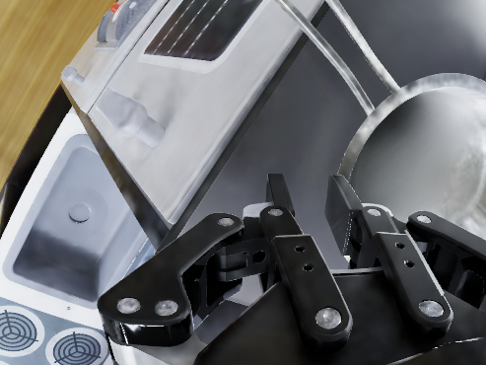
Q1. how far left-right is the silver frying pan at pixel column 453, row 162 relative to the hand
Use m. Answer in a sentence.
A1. The arm's lateral step to align the jaws with the silver frying pan at pixel column 453, row 162 is 0.10 metres right.

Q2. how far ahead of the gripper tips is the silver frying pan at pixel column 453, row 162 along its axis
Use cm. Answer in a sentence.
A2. Moving straight along its axis, the tool tip reaches the level of the silver frying pan at pixel column 453, row 162 after 3 centimetres.

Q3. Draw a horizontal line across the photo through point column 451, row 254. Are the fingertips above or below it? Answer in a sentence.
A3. In the photo, the fingertips are above point column 451, row 254.

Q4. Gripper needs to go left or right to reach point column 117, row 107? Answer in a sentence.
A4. For alignment with point column 117, row 107, the direction of travel is left.

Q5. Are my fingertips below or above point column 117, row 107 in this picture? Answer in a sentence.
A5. In the picture, the fingertips are below point column 117, row 107.

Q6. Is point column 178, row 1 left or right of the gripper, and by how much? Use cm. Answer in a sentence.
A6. In the left-right direction, point column 178, row 1 is displaced from the claw by 9 centimetres left.

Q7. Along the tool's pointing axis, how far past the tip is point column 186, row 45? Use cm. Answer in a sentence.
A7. Ignoring sideways offset, point column 186, row 45 is ahead of the fingertips along the approach axis by 12 centimetres.

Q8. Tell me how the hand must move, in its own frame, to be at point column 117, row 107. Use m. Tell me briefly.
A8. It's 0.10 metres left, 0.03 metres up and 0.05 metres forward.

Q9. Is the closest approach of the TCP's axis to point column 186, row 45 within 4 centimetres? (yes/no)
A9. no

